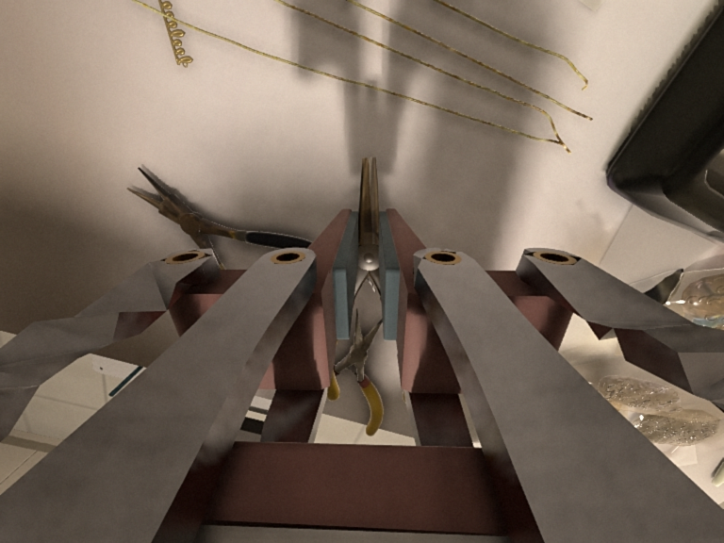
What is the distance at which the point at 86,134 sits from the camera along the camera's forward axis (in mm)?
138

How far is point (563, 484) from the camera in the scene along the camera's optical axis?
0.014 meters

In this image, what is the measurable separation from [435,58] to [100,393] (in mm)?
2002

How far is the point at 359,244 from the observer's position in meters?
0.108

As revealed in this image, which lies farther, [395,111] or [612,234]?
[612,234]

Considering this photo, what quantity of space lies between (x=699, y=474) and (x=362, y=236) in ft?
1.402

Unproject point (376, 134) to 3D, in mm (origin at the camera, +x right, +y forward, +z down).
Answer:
(8, 135, -72)

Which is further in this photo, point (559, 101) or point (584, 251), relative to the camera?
point (584, 251)

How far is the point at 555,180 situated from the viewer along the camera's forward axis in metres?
0.142

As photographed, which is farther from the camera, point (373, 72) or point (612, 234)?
point (612, 234)

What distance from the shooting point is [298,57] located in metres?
0.122

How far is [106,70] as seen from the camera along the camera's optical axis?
0.126 meters

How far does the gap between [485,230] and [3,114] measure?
27.1 cm

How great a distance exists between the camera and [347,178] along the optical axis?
0.475 feet

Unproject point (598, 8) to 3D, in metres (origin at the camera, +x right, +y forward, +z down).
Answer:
(0.103, 0.112, -0.115)

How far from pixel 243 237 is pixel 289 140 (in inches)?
2.39

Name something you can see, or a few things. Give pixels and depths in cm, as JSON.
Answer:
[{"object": "yellow handled pliers", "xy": [358, 352], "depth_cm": 18.9}, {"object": "gold name charm", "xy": [172, 24], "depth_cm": 11.7}, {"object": "black handled pliers", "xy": [264, 238], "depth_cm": 15.2}]

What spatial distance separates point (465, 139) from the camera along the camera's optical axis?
0.135 metres
